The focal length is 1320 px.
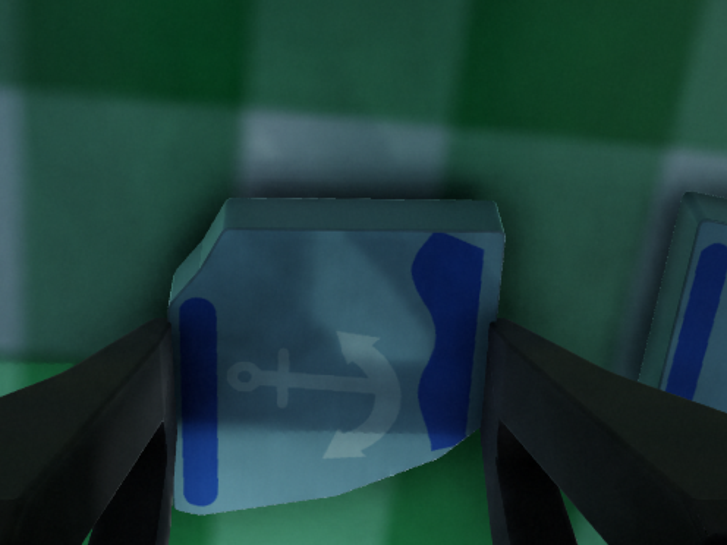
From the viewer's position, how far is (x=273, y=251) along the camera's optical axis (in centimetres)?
15.2

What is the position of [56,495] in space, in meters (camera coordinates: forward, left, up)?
(0.097, 0.023, -0.017)

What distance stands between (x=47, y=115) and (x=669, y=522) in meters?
0.092

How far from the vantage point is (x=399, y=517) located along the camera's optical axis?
18.5 centimetres

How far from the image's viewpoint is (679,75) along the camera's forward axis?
0.155 m

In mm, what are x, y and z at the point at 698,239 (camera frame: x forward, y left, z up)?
(156, -39, 4)

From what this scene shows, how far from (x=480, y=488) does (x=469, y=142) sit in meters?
0.052

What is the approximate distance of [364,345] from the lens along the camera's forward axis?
0.523 feet

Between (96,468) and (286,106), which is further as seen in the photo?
(286,106)

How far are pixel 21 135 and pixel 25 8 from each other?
0.016m

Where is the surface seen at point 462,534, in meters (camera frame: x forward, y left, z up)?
(0.187, -0.014, -0.037)

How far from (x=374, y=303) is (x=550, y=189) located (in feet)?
0.086

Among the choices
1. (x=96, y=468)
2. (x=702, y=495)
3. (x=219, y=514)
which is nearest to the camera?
(x=702, y=495)

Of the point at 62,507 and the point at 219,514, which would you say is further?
the point at 219,514

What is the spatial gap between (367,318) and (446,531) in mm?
44

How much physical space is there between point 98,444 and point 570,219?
0.074 metres

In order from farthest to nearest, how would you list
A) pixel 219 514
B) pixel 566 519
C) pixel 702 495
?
pixel 219 514 > pixel 566 519 > pixel 702 495

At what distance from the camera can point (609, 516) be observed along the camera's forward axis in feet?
0.354

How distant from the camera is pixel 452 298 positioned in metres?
0.157

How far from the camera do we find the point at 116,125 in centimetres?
15.5

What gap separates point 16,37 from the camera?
0.490 feet

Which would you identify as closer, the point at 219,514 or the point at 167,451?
the point at 167,451

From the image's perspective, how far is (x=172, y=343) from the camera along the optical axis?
0.158 meters
